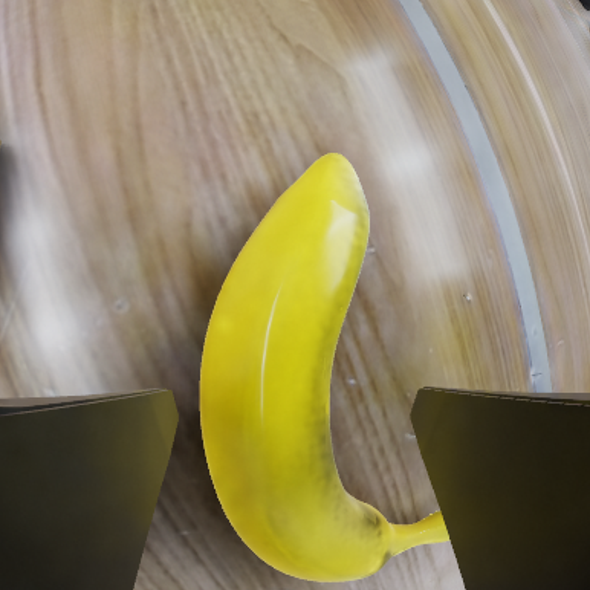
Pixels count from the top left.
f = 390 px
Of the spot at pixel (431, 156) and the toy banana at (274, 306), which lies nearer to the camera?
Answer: the toy banana at (274, 306)
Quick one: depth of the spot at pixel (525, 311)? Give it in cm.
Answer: roughly 19.5cm
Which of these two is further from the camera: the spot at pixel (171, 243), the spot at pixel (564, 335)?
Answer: the spot at pixel (564, 335)
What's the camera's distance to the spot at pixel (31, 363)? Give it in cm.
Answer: roughly 10.5cm
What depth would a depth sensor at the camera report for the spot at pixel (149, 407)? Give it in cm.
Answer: roughly 7.8cm
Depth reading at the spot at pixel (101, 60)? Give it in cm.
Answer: roughly 11.7cm
